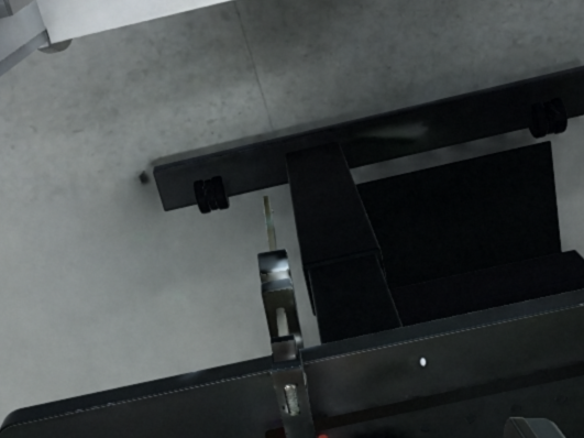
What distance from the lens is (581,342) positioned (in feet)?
1.513

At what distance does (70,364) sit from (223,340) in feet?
0.789

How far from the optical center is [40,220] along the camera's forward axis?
3.814 feet

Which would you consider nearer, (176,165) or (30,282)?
(176,165)

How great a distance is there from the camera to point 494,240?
3.815 ft

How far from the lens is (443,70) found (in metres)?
1.114

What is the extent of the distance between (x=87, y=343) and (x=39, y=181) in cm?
26.5

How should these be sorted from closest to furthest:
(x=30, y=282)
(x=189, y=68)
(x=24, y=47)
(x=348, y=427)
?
1. (x=348, y=427)
2. (x=24, y=47)
3. (x=189, y=68)
4. (x=30, y=282)

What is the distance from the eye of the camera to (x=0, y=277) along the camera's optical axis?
119.2 cm

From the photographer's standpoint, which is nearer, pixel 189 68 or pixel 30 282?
pixel 189 68

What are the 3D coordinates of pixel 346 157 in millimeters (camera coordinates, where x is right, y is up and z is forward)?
(74, 82, 1116)

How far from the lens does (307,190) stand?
37.45 inches

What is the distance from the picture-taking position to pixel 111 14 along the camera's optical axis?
0.629m

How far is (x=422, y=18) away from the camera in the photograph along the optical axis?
108.8cm

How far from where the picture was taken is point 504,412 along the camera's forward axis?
1.514 feet

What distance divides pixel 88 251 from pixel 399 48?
0.520 metres

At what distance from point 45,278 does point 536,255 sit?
2.324 ft

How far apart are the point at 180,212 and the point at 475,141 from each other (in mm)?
423

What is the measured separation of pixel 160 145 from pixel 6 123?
21.0 centimetres

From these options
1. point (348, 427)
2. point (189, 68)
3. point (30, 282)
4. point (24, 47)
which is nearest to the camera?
point (348, 427)

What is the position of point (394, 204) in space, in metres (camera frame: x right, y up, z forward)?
(0.140, 0.020, 1.136)

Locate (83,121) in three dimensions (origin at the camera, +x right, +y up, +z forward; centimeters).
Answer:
(-28.4, 13.2, 111.4)

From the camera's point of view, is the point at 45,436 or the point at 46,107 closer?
the point at 45,436
